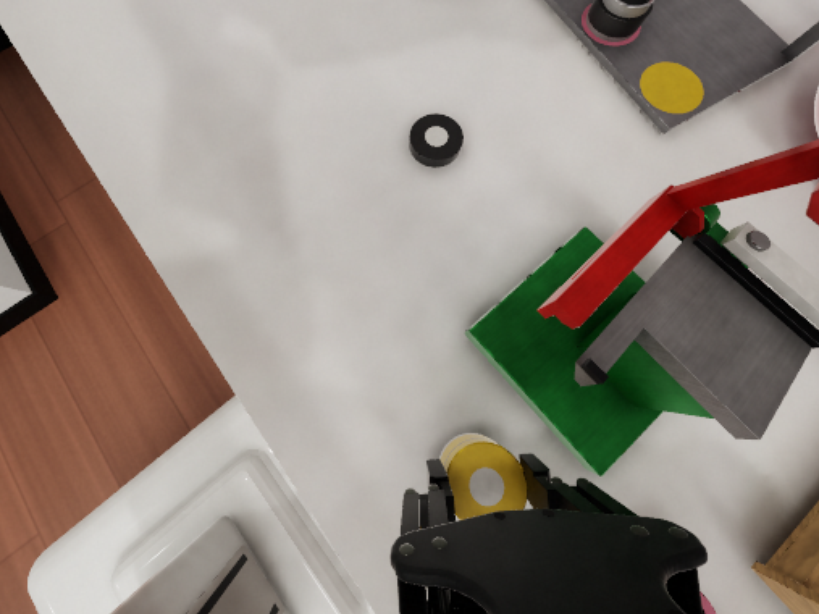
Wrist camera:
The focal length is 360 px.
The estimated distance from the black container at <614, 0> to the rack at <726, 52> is 98mm.
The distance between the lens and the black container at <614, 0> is 250mm.
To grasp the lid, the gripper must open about 36mm.
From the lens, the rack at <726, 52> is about 267mm away.
